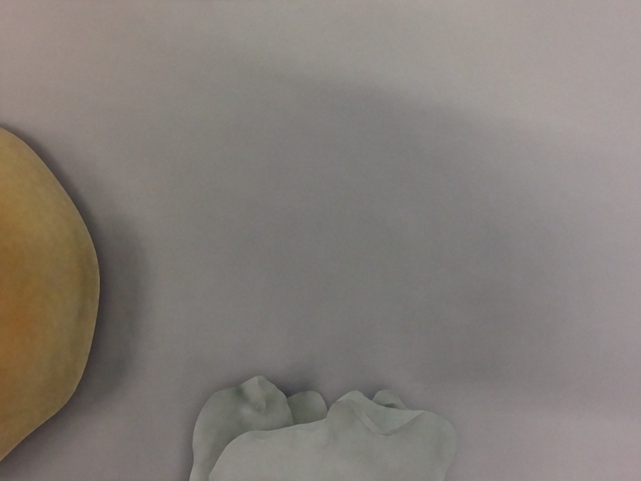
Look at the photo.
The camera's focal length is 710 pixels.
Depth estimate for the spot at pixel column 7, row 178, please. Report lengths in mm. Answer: 183
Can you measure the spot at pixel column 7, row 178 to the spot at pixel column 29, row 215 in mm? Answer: 12
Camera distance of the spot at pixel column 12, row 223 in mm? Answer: 179
